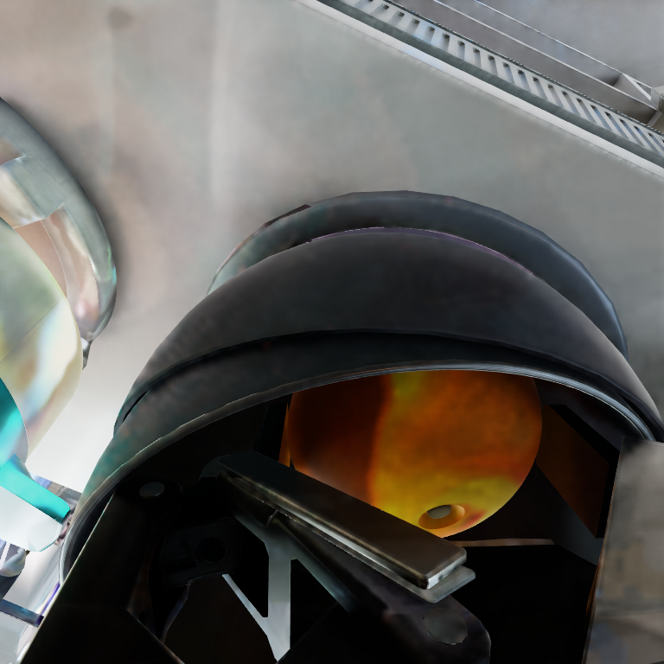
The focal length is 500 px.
camera depth of the spot at (328, 515): 8.0 cm
camera depth of the spot at (521, 367): 10.0 cm
camera depth of the black bowl @ (458, 290): 11.0 cm
camera depth of the spot at (303, 499): 8.7 cm
camera depth of the spot at (357, 599): 7.3 cm
